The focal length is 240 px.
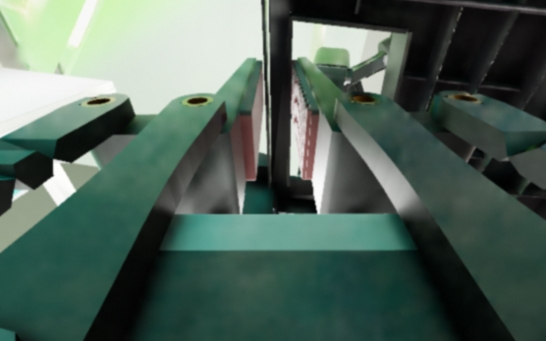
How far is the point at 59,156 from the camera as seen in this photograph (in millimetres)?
34

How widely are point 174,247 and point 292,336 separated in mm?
14

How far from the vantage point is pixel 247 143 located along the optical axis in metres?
0.06

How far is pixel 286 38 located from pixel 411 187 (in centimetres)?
10.0

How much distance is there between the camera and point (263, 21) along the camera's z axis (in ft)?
0.31

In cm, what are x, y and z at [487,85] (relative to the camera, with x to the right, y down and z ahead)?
(9.0, -3.5, 10.1)

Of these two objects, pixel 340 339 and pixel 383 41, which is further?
pixel 383 41

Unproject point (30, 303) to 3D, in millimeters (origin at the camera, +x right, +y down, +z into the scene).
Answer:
(-15, 8, 14)

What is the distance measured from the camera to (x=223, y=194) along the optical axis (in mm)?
53

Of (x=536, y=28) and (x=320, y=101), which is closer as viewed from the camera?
(x=320, y=101)

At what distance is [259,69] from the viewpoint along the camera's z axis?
0.10 meters

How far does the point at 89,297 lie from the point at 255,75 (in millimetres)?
87

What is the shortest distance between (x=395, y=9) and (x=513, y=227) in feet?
0.37

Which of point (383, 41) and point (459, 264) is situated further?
point (383, 41)

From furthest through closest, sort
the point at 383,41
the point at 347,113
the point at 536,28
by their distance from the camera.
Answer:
1. the point at 383,41
2. the point at 536,28
3. the point at 347,113

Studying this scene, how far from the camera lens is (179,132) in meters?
0.04

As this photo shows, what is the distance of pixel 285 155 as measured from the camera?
5.22 inches

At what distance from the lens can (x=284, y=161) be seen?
13.5cm

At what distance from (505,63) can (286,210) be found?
119mm

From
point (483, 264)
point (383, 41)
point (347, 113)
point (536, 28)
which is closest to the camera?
point (483, 264)

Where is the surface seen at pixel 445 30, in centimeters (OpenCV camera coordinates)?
(6.6, -5.4, 9.4)

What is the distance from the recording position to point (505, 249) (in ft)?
0.06
